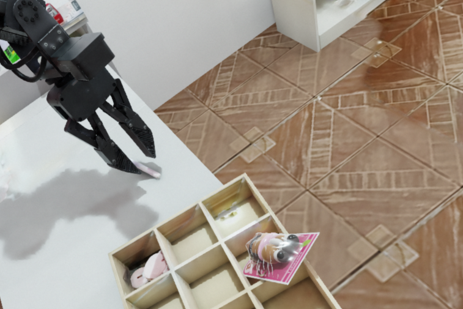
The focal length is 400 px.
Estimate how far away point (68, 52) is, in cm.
43.9
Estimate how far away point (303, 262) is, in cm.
44.5
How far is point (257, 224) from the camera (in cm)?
49.0
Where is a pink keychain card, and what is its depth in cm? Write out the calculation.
Position in the image: (281, 251)
Edges: (277, 282), (283, 233)
Apparent size = sqrt((283 - 277)^2 + (282 - 233)^2) = 49 px
Real size: about 5.1 cm
Depth = focal length * real size / apparent size = 400 * 5.1 / 49 = 41.6 cm
